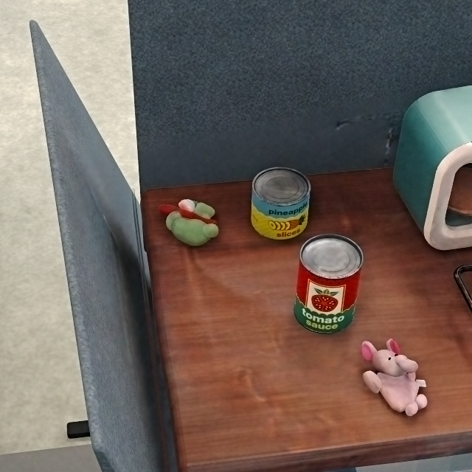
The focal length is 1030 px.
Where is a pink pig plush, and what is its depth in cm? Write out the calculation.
Location: (388, 364)
Opposite edges: (362, 345), (423, 406)
Span in pixels = √((423 - 362)² + (406 - 345)²) = 86 px
True span ≈ 8.4 cm
Depth = focal length · true span / span in pixels = 1030 · 8.4 / 86 = 100.6 cm
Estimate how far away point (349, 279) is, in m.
1.004
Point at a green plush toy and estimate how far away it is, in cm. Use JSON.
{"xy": [195, 216], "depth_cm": 113.8}
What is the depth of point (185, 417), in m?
0.974
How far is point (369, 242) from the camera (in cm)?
115.0
